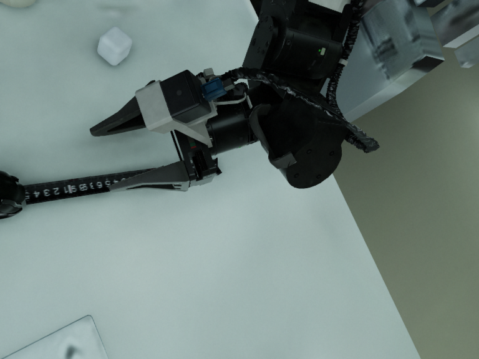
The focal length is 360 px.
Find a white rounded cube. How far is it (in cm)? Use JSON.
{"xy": [108, 47], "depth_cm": 45.8}
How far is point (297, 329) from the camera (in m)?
0.512
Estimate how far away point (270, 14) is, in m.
0.327
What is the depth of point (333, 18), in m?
0.328
